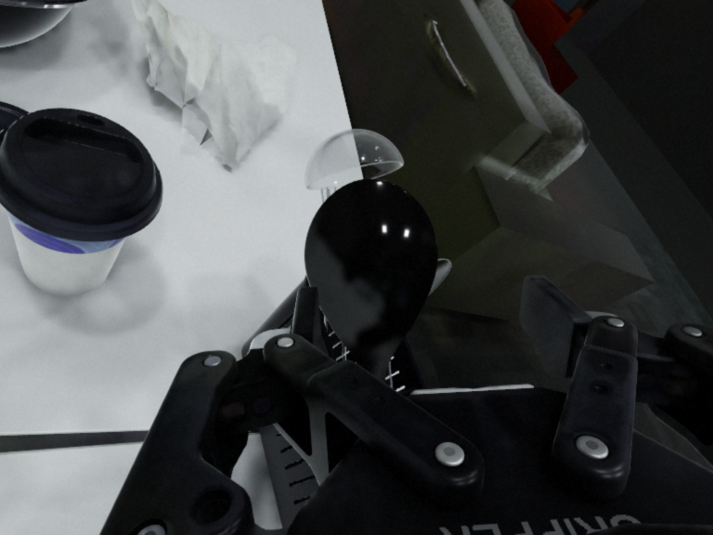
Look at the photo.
[request] Is the black spoon at (367, 233) farther from the camera than the white tissue at (253, 77)?
[reply] No
[request] Estimate the camera's range to the clear spoon at (343, 168).
[reply] 20.3 cm
[request] If I'm looking through this camera, how far away is the spot at pixel (463, 467)?
[reply] 7.1 cm
[request] How far from the camera would you say the spot at pixel (71, 228) is?
[reply] 20.6 cm
